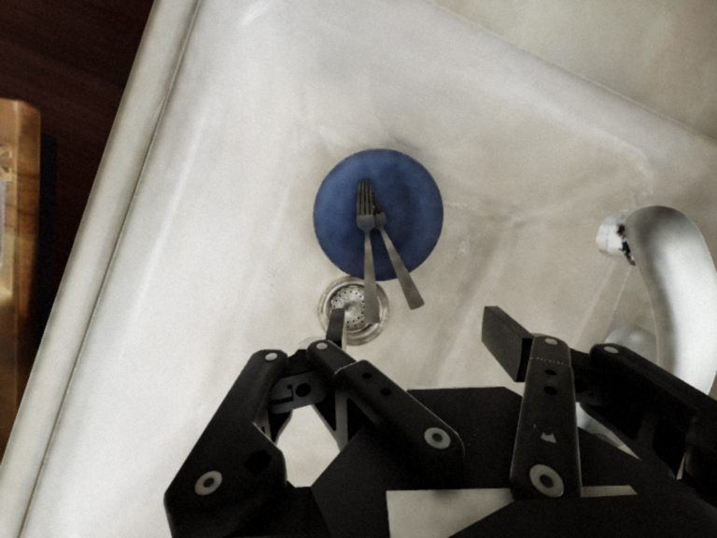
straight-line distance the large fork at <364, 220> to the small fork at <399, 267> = 88 mm
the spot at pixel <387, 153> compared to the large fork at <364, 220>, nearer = the spot at pixel <387, 153>
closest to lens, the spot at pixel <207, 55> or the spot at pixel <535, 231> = the spot at pixel <207, 55>
